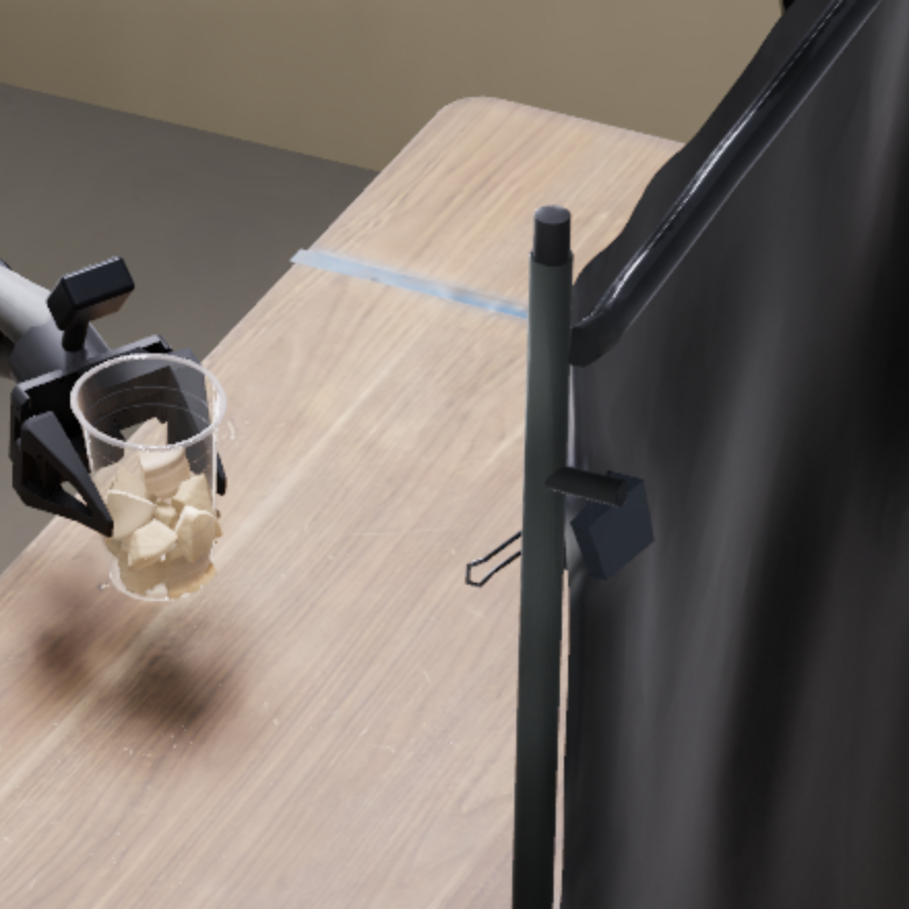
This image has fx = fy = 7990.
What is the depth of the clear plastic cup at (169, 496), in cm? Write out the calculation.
True size ≈ 13.9 cm
Endpoints: (137, 353), (189, 584)
Size in pixels = √((189 − 137)² + (584 − 353)²) = 237 px
Depth = focal length × true size ÷ size in pixels = 7990 × 13.9 ÷ 237 = 468.6 cm
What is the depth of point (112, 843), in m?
4.630
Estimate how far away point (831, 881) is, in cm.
403.0
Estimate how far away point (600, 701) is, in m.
3.576
